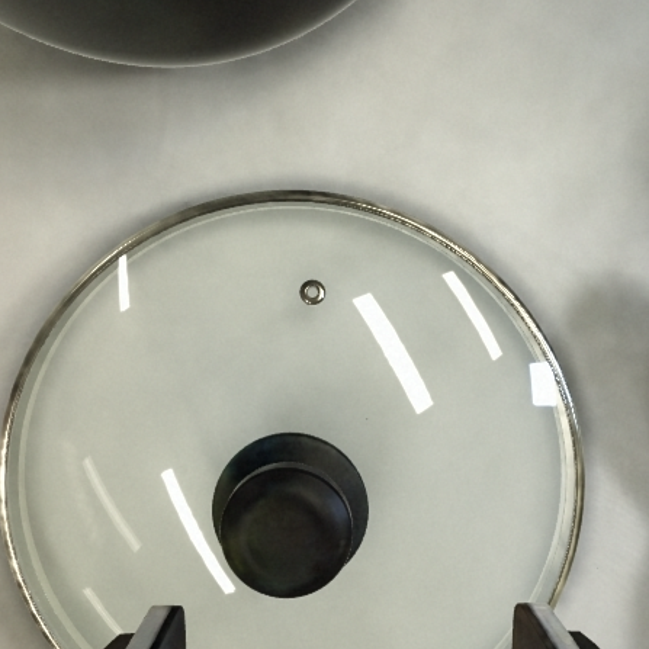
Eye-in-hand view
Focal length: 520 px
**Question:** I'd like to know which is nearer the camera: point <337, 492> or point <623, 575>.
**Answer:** point <337, 492>

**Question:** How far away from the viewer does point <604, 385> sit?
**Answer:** about 9.0 inches

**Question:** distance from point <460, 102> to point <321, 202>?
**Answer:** about 3.0 inches

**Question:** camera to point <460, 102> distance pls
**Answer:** about 8.9 inches

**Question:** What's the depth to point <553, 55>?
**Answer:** about 8.8 inches

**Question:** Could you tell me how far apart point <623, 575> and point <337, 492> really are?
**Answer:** about 6.0 inches

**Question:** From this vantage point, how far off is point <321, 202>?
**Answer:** about 8.4 inches

